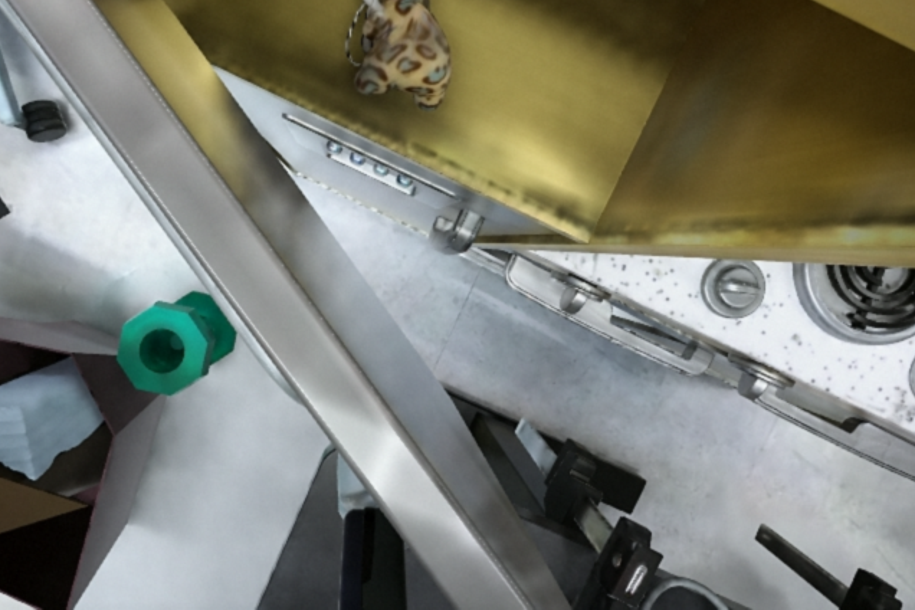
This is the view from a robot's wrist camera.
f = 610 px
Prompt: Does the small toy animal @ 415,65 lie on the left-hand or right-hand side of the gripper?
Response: right

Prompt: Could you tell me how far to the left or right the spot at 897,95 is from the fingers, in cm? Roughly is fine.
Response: right 14 cm

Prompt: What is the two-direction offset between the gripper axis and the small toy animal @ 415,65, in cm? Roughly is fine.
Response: right 2 cm, then up 5 cm

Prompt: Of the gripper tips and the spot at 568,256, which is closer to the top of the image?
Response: the spot at 568,256

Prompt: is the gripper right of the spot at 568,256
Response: no

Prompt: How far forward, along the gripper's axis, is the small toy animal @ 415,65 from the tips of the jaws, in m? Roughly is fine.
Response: 0.21 m

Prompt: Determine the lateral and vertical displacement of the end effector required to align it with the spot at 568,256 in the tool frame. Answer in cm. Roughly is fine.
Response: right 16 cm, then down 13 cm

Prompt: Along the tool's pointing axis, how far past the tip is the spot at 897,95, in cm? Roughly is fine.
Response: 9 cm

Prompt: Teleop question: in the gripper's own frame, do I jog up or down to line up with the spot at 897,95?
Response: up

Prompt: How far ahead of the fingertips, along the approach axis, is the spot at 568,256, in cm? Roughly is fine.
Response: 38 cm

